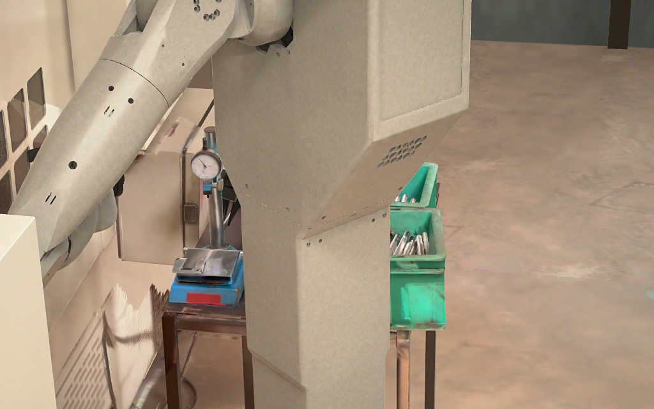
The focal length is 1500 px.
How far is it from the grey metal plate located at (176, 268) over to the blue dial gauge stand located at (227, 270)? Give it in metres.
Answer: 0.10 m
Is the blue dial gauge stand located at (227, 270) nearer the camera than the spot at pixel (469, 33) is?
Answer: no
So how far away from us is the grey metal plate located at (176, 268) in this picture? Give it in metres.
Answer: 2.87 m
